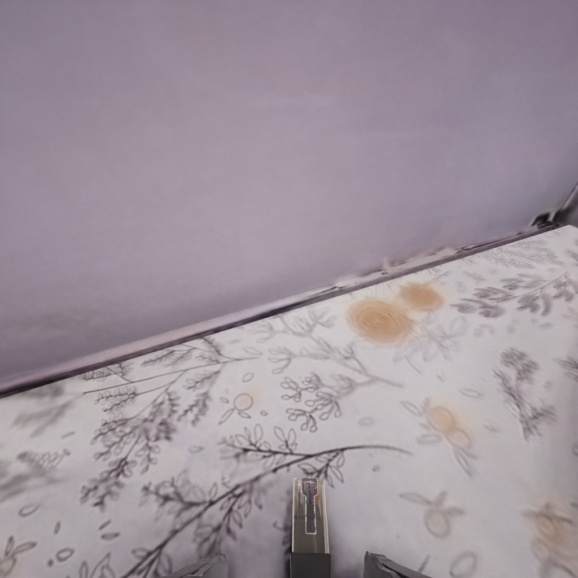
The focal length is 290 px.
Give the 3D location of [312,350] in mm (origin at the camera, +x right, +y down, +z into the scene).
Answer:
(14, 35, 166)

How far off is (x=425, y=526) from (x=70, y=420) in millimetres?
155

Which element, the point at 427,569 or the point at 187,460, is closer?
the point at 427,569

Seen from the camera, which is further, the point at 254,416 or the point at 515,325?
the point at 515,325

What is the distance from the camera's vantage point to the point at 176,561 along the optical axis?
98mm

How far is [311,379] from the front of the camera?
0.15m

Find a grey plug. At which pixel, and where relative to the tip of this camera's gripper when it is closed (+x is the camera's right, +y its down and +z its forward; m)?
(311, 529), offset (0.005, 0.005, 0.007)

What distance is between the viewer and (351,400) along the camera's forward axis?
14.3cm

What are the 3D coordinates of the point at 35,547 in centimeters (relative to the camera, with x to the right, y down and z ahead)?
(-8.8, 8.9, 10.1)

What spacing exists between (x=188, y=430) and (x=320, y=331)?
88mm

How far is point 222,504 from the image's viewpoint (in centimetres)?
11.0

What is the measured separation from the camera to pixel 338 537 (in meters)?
0.10

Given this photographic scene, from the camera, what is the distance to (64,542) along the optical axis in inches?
4.00

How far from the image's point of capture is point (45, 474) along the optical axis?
117mm

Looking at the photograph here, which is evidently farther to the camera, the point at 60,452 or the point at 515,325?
the point at 515,325

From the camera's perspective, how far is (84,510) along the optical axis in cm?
10.9

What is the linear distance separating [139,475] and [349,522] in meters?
0.08
